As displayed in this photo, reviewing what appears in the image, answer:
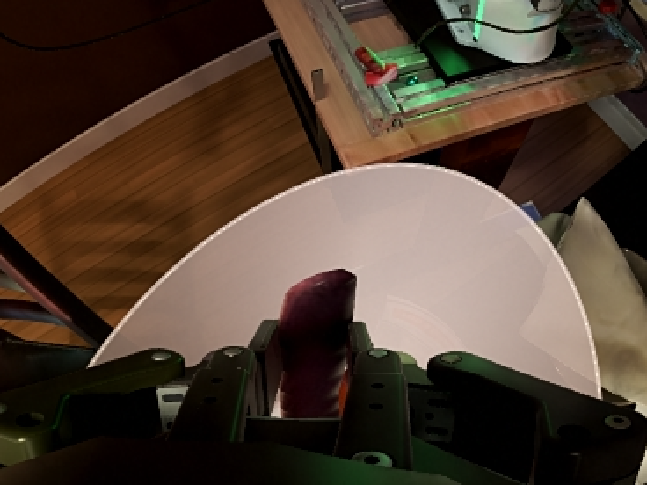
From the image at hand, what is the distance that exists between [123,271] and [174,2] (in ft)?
2.805

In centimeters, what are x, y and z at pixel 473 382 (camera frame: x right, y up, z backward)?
(3.4, -3.2, -9.7)

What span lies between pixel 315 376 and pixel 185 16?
1.444 m

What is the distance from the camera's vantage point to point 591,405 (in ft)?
0.246

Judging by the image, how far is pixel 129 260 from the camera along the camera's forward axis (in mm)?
1339

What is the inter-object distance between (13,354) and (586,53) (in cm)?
118.7

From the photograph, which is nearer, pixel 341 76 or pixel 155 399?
pixel 155 399

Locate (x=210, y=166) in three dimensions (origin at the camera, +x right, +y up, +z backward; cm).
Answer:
(-37.5, 25.0, -145.8)

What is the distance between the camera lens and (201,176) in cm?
144.4

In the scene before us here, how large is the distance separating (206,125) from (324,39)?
3.267ft

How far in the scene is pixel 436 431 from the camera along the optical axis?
0.106 m

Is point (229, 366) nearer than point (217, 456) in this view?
No

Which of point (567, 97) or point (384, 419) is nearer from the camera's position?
point (384, 419)

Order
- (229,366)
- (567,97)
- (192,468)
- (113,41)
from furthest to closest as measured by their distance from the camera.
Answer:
(113,41) → (567,97) → (229,366) → (192,468)

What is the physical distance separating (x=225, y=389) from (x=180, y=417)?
0.043ft

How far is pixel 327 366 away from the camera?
0.163m

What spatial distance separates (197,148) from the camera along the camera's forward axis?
58.69 inches

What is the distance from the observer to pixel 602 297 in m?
0.407

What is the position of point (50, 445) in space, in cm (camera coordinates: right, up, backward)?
(-4.9, -3.7, -6.7)

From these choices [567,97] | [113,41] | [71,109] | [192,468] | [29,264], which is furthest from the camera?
[71,109]

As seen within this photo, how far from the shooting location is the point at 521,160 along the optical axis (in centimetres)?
140.0

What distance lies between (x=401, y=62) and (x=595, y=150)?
1202mm

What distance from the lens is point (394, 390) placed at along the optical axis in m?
0.083
